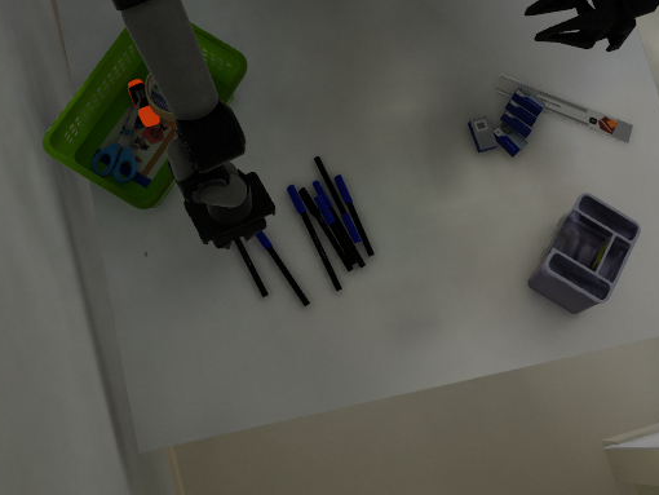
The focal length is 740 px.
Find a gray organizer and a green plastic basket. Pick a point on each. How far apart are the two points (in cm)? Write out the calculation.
Gray organizer: at (593, 241), depth ≈ 109.0 cm
Green plastic basket: at (88, 133), depth ≈ 106.5 cm
Offset across the image ≈ 75.2 cm
Depth offset = 109.0 − 106.5 = 2.5 cm
Total distance = √(offset across the image² + depth offset²) = √(75.2² + 2.5²) = 75.2 cm
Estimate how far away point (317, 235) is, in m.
1.078
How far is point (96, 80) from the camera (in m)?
1.020
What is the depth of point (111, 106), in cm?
108.3
